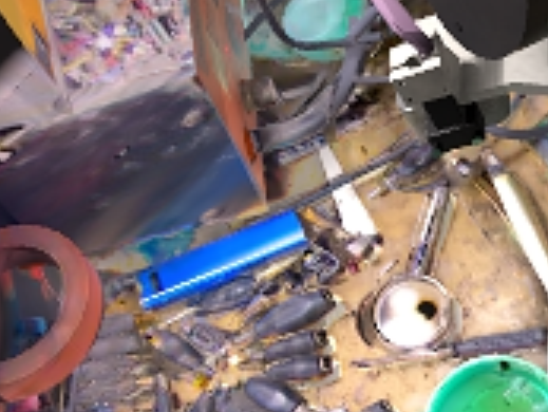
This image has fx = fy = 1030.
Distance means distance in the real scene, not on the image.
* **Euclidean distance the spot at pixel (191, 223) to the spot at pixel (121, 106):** 11cm
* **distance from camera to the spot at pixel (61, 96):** 45cm
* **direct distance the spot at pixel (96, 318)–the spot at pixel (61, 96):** 9cm
